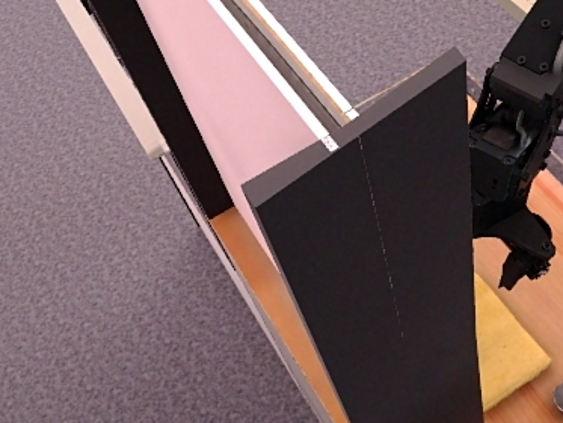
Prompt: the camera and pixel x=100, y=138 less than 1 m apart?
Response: no

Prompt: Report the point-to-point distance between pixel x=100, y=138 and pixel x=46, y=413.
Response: They're about 0.63 m apart.

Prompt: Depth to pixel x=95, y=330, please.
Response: Its depth is about 1.45 m.

